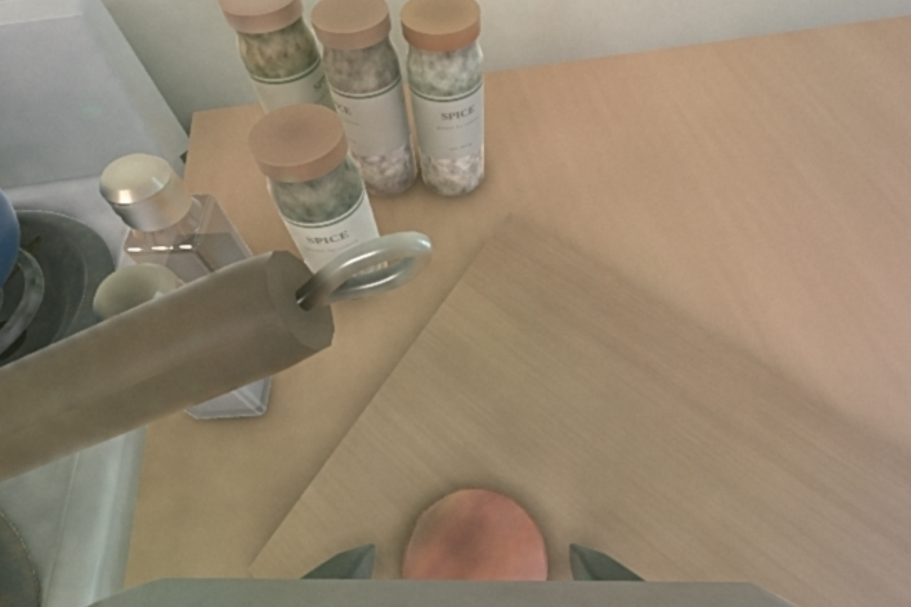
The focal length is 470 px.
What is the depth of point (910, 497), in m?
0.215
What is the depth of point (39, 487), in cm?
25.4
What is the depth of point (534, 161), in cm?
37.3
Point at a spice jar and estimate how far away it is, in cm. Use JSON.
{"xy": [364, 68], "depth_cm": 27.4}
